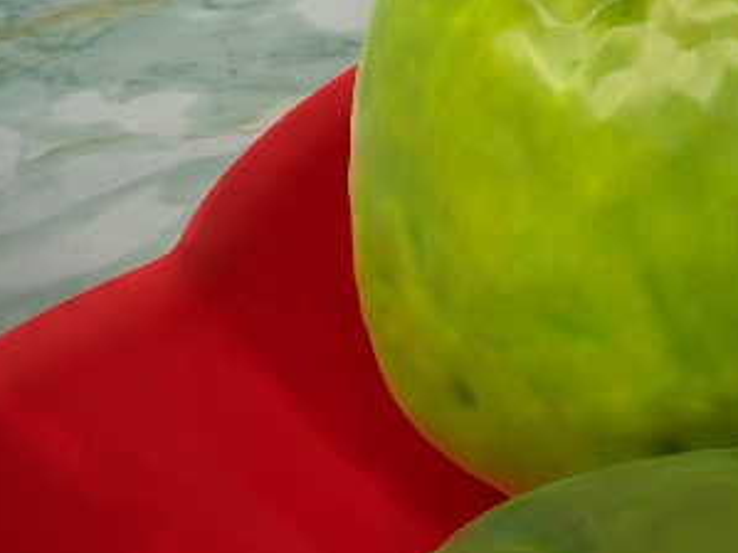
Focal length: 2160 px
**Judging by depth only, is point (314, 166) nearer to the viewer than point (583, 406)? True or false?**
False

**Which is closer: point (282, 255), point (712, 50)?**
Closer: point (712, 50)

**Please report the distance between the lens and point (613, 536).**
Roughly 14.9cm from the viewpoint.

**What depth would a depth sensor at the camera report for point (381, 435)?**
It's roughly 21.9cm from the lens.

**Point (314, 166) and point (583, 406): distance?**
Around 6.5cm.

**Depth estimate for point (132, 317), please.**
21.4cm or so.

